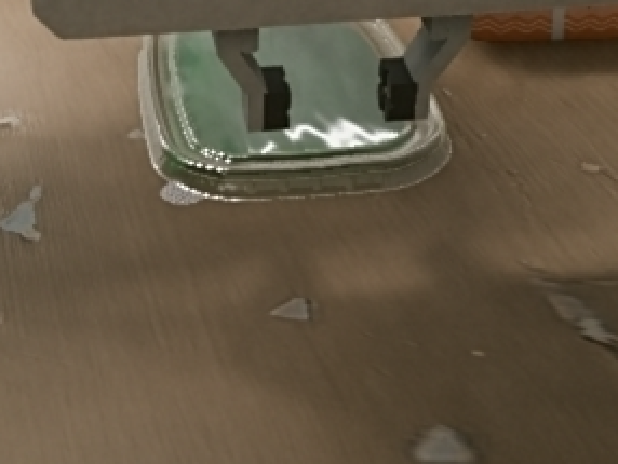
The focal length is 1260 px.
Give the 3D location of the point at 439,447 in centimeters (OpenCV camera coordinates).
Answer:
(3.7, 6.2, 36.6)

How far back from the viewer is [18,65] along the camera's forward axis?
0.573 meters

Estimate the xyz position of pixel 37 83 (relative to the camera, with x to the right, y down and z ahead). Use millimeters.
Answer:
(-122, -67, 559)

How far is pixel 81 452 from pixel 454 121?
241 mm

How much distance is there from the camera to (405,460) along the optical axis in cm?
36.1

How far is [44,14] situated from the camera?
14.89 inches

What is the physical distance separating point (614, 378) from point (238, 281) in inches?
5.00

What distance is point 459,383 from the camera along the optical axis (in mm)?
390

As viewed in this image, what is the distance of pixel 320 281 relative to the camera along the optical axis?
0.433 meters

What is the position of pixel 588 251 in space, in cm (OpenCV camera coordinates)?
(9.9, 0.7, 45.2)

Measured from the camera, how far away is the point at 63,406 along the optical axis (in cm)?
37.6

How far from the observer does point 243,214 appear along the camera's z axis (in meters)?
0.468

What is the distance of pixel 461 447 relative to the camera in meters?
0.366

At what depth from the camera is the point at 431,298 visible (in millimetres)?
426
